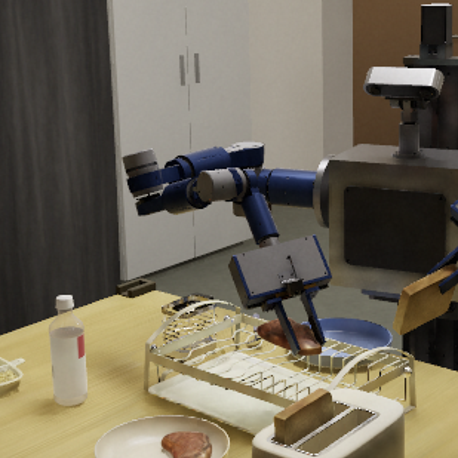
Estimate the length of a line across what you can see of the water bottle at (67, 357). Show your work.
Real span ≈ 17.5 cm
Edges: (65, 310), (71, 405)
Apparent span = √((71 − 65)² + (405 − 310)²) = 95 px
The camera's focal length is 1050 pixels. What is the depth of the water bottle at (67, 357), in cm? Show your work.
Depth = focal length × real span / apparent span = 1050 × 17.5 / 95 = 193.4 cm
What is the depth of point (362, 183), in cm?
209.1
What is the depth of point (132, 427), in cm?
173.8
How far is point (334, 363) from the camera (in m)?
2.002
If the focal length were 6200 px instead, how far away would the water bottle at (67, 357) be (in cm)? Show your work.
Depth = focal length × real span / apparent span = 6200 × 17.5 / 95 = 1142.1 cm
